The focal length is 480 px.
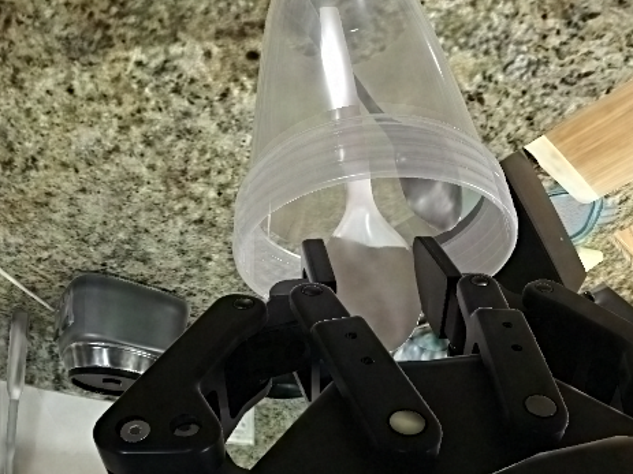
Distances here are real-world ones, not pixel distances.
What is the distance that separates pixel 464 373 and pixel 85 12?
29.9 centimetres

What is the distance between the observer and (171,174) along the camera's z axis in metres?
0.406

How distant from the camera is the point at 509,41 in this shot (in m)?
0.298

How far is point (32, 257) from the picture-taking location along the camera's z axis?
1.665ft

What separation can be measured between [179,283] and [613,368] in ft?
1.743

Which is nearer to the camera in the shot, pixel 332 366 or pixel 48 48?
pixel 332 366

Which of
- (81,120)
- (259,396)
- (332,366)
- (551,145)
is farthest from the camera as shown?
(551,145)

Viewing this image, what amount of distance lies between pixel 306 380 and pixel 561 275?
0.399 metres

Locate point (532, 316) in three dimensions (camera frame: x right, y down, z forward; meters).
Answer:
(0.060, 0.021, 0.124)

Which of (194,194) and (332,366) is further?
(194,194)

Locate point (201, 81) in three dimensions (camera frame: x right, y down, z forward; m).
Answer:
(-0.080, -0.111, 0.323)

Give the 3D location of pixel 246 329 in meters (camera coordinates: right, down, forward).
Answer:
(-0.016, 0.022, 0.111)

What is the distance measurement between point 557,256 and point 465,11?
282mm

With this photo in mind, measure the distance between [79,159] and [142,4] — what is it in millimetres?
167

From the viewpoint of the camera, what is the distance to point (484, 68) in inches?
12.61

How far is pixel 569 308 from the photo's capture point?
0.382ft

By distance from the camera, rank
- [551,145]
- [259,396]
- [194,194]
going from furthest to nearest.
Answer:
[551,145], [194,194], [259,396]

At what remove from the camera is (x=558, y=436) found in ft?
0.234

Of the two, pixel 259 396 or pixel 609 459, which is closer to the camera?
pixel 609 459

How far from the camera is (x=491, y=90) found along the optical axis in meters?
0.338

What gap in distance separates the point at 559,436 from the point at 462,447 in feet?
0.058

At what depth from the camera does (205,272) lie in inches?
22.04

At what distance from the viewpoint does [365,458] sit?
75 mm
